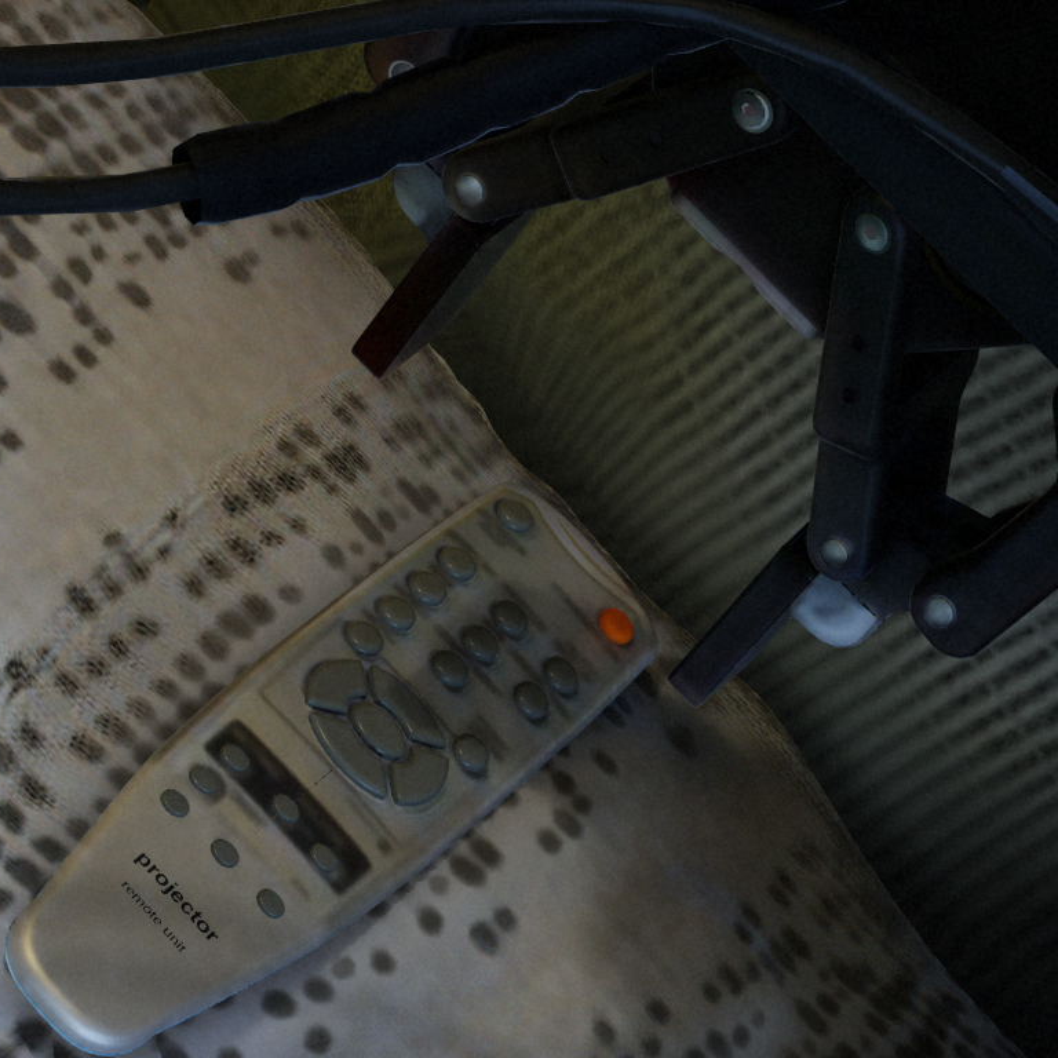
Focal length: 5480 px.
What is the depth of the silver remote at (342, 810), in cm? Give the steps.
Actual size: about 4.5 cm
Endpoints: (234, 680), (404, 884)
Apparent size = sqrt((404 - 234)^2 + (884 - 680)^2) = 266 px
Depth = focal length * actual size / apparent size = 5480 * 4.5 / 266 = 92.7 cm
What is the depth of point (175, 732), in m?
0.915
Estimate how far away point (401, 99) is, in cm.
67.6
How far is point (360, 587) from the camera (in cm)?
95.5
